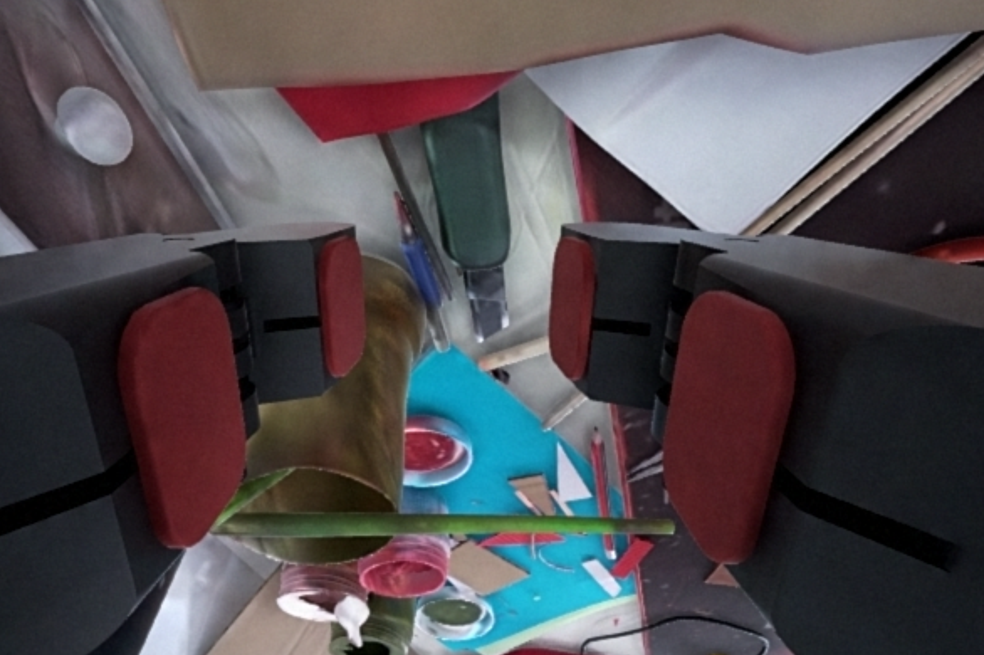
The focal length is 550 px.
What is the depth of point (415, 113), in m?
0.171
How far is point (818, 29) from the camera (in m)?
0.137
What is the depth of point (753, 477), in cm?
6.4
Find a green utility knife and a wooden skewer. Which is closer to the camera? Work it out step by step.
Green utility knife: at (465, 205), depth ≈ 20.8 cm
Wooden skewer: at (932, 84), depth ≈ 17.4 cm
Comparison: 17.4 < 20.8
Closer: wooden skewer
